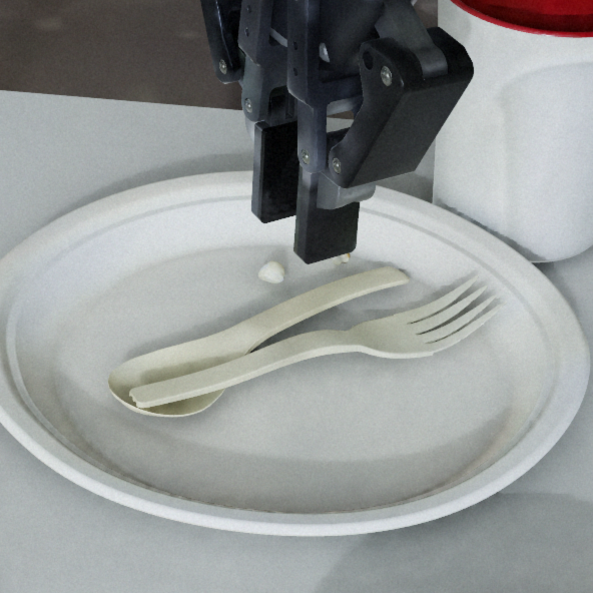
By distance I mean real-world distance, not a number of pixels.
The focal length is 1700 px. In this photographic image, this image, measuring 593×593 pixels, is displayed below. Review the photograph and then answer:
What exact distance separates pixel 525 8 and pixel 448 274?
0.404 feet

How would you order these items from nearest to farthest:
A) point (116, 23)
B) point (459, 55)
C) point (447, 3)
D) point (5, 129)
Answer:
1. point (459, 55)
2. point (447, 3)
3. point (5, 129)
4. point (116, 23)

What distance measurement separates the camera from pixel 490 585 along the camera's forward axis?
54.1 cm

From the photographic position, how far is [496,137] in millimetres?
661

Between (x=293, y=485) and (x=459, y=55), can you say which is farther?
(x=293, y=485)

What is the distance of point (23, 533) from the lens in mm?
550

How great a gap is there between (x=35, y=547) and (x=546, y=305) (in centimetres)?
21.7

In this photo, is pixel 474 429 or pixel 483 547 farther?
pixel 474 429

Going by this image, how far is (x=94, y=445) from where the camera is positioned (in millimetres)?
584

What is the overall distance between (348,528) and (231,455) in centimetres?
7.0

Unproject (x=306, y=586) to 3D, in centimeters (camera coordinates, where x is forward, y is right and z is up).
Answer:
(53.6, 0.3, -9.2)

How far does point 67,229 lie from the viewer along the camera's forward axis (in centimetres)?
66.6

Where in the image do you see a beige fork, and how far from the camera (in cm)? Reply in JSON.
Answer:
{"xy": [378, 343], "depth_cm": 62.9}

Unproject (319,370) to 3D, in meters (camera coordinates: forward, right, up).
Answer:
(0.626, 0.008, -0.027)

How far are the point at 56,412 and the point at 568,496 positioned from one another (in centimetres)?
17.9

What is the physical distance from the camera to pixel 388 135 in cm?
51.4

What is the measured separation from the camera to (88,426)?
593 mm

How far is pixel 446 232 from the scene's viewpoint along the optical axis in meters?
0.68
